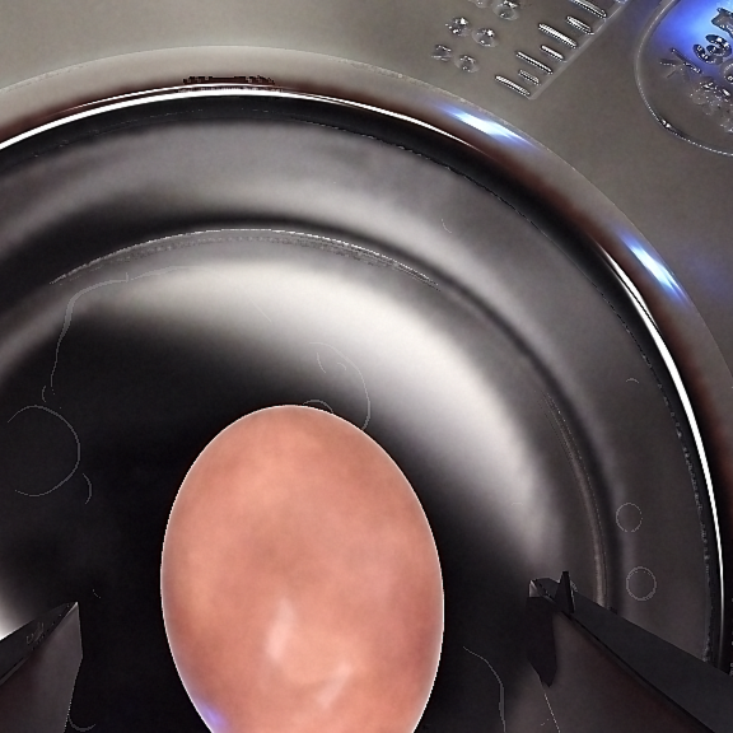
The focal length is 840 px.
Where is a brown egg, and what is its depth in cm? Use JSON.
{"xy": [281, 614], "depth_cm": 10.8}
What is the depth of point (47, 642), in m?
0.11
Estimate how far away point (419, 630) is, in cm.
11.5
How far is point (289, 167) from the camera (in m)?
0.16
